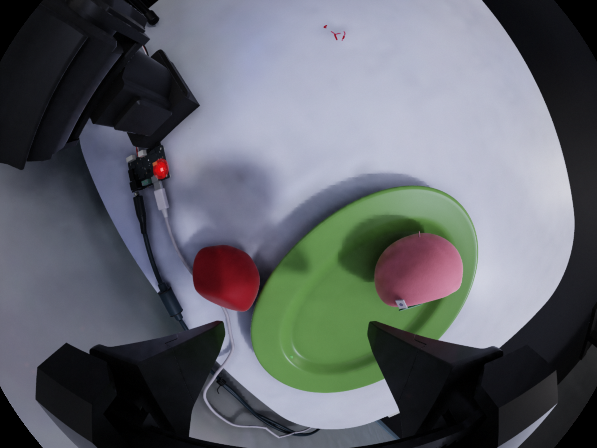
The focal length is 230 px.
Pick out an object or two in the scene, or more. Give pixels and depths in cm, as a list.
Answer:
- circuit board (152, 162): 17.6 cm
- pink peach toy (439, 273): 12.0 cm
- black cable (169, 299): 19.2 cm
- white cable (218, 371): 20.5 cm
- red toy (227, 288): 14.7 cm

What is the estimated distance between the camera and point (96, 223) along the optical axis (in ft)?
0.707

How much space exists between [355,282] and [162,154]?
0.198m

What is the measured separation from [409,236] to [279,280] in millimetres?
101

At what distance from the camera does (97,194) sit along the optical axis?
0.234m

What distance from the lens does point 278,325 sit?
0.607 feet

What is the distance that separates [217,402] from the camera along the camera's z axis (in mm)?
228

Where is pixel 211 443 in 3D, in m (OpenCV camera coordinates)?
(-0.029, 0.072, 0.049)

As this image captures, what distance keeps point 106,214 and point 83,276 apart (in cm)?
10.2

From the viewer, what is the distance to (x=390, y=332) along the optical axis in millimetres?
100

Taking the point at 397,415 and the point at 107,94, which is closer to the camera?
the point at 107,94

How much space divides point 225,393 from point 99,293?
20.6cm

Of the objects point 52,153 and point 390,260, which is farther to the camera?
point 390,260

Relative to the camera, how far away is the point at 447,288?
0.393 ft

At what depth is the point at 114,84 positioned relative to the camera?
90 millimetres

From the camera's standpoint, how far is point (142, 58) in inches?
4.00

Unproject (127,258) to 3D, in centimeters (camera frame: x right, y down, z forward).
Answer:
(-21.8, 4.4, 24.2)

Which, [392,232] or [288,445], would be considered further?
[288,445]
